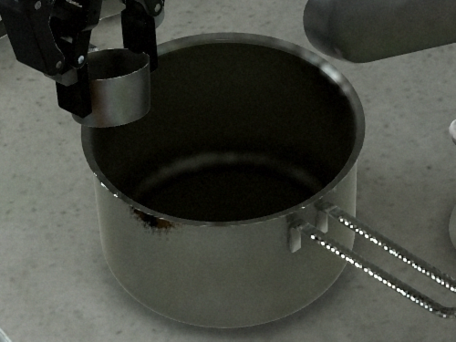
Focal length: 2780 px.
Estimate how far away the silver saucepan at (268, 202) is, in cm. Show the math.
Actual span ≈ 18.2 cm
Opposite edges: (261, 34), (273, 321)
Span in pixels = √((273 - 261)² + (321 - 34)²) = 287 px
Distance = focal length · actual span / span in pixels = 2780 · 18.2 / 287 = 176.3 cm
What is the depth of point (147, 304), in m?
1.69
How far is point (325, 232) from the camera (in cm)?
165.0
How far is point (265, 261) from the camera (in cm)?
164.1
